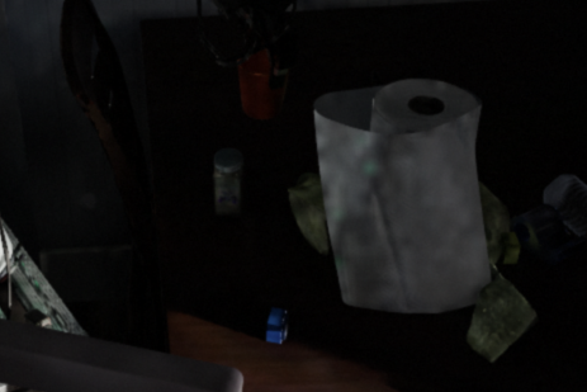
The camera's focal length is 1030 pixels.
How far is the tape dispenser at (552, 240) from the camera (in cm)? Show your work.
Real span ≈ 8.2 cm
Opposite edges: (530, 210), (565, 258)
Span in the image = √((565 − 530)² + (258 − 210)²) = 59 px
Distance from the camera = focal length × real span / span in the image = 1030 × 8.2 / 59 = 143.2 cm
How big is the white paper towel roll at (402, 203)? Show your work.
Real span ≈ 31.4 cm
Opposite edges: (396, 81), (409, 313)
Span in the image = √((409 − 396)² + (313 − 81)²) = 232 px
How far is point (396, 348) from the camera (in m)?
1.33
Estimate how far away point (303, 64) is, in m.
1.91
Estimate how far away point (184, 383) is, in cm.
63.6
